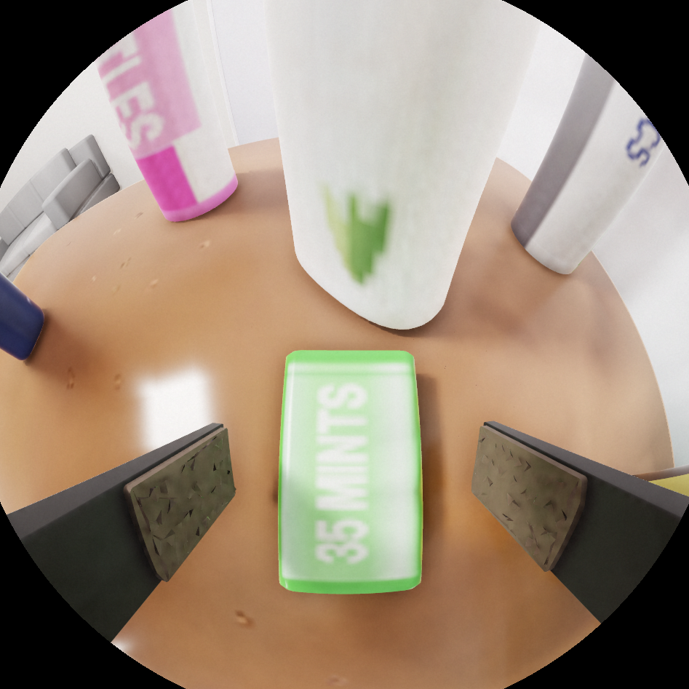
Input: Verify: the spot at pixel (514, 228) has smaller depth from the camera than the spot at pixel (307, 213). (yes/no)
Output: no
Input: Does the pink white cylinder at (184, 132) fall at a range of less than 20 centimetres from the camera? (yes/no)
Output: yes
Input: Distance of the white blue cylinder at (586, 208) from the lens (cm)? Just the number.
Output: 9.2
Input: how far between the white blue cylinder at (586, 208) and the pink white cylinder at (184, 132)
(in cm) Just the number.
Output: 25.2
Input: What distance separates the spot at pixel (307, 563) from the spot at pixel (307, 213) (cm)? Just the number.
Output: 11.7
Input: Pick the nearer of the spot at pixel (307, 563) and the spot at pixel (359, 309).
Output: spot at pixel (307, 563)
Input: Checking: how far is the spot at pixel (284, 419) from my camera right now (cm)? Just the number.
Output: 8.2
